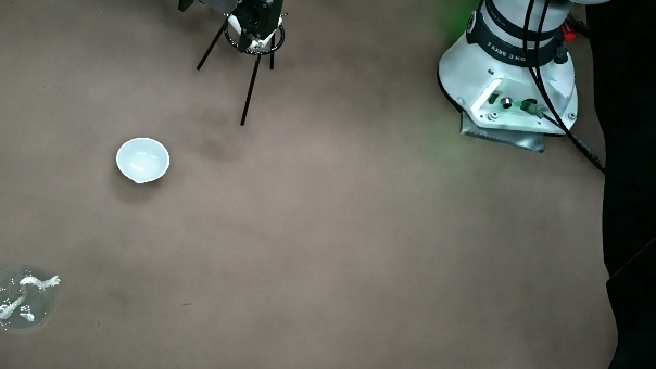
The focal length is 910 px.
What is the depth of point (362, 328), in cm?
113.1
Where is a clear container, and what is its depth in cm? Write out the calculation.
Position in the image: (17, 293)
Endpoints: (5, 331), (37, 266)
Size in pixels = √((37 − 5)² + (331 − 266)²) = 72 px
True size ≈ 7.8 cm
Distance from the camera = focal length × true size / size in pixels = 910 × 7.8 / 72 = 98.6 cm
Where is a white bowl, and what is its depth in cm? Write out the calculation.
Position in the image: (142, 162)
Endpoints: (126, 142), (160, 176)
Size in pixels = √((160 − 126)² + (176 − 142)²) = 48 px
True size ≈ 6.3 cm
Distance from the camera = focal length × true size / size in pixels = 910 × 6.3 / 48 = 119.4 cm
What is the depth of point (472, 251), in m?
1.232
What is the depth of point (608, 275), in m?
1.260
